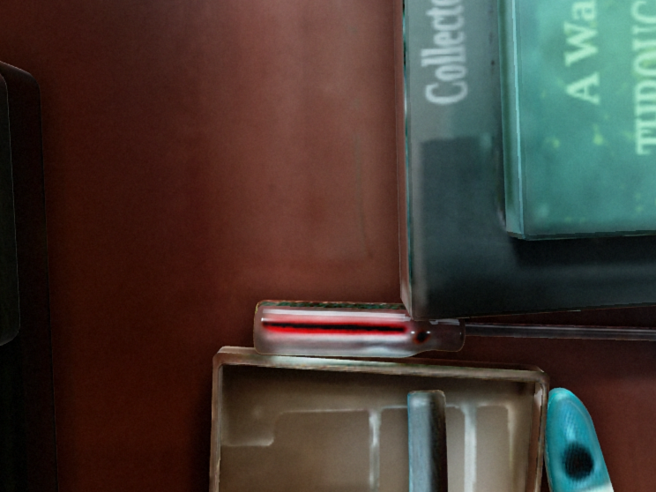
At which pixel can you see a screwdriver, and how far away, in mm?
[319,336], 187 mm

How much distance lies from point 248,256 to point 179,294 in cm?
2.2

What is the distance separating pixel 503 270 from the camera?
16.7cm

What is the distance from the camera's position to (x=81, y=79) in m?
0.198

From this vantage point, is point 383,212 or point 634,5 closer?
point 634,5

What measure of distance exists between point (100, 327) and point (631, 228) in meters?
0.143

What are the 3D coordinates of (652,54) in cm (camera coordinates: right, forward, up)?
(6.8, 14.7, 4.0)

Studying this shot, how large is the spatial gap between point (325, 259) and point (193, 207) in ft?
0.131

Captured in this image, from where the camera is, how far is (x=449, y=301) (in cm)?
16.8

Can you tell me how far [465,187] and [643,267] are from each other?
46 millimetres

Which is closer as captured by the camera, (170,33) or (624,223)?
(624,223)

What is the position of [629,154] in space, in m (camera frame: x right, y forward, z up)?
(0.064, 0.149, 0.019)

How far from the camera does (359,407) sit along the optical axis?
0.200 meters

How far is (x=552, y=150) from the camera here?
149 mm

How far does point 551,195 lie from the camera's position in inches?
5.89

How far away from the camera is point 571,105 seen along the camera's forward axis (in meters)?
0.148

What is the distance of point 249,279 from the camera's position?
20.1 cm

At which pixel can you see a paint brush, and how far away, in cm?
(583,488), 19.6 cm
